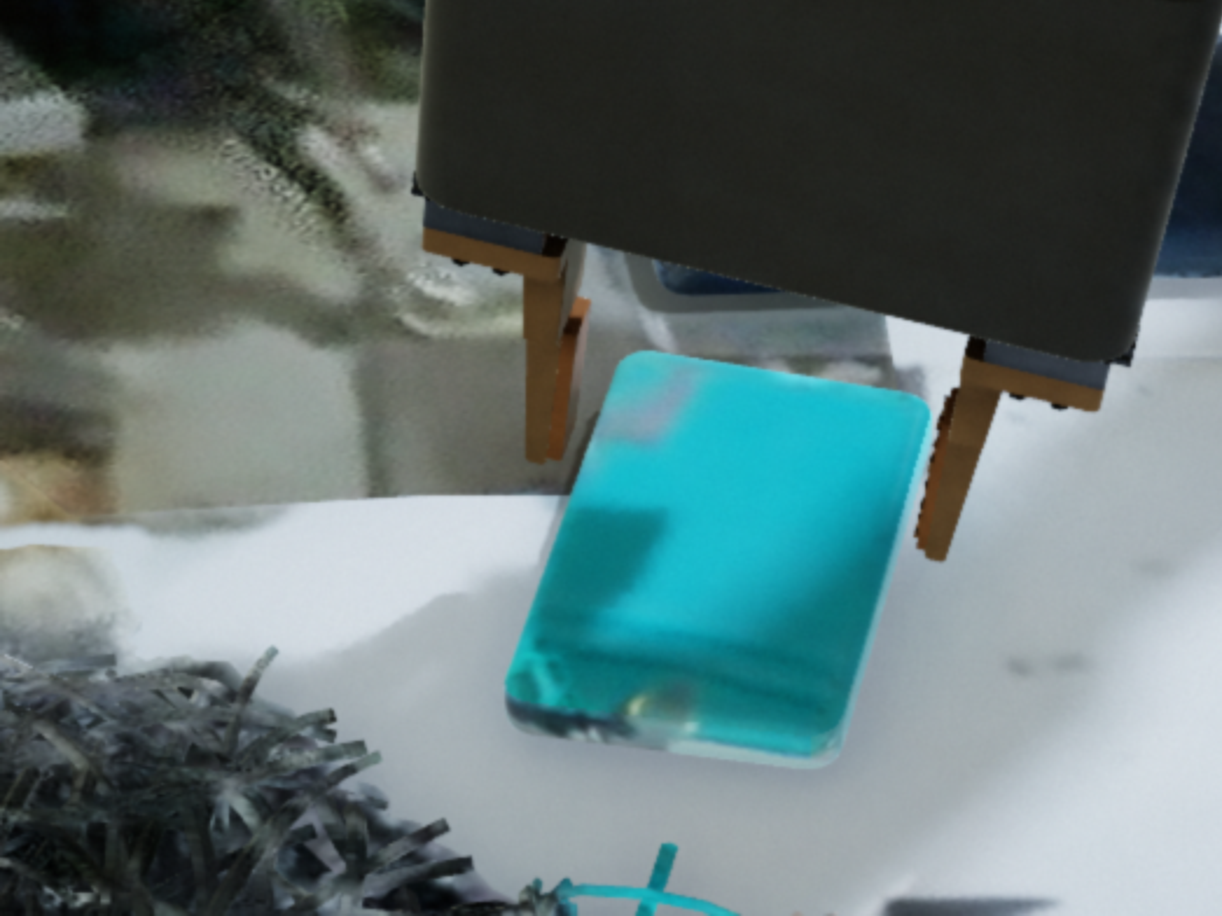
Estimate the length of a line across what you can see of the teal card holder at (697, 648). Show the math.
True size: about 7.0 cm
Edges: (563, 518), (882, 611)
Size in the image = sqrt((882 - 563)^2 + (611 - 518)^2) = 332 px
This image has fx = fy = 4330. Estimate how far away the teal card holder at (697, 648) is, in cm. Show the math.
Depth = focal length * true size / size in the image = 4330 * 7.0 / 332 = 91.3 cm
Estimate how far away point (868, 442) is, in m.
0.908
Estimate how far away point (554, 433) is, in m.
0.869
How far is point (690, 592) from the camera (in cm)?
87.4
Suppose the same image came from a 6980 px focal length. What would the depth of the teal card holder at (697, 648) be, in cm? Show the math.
Depth = focal length * true size / size in the image = 6980 * 7.0 / 332 = 147.2 cm
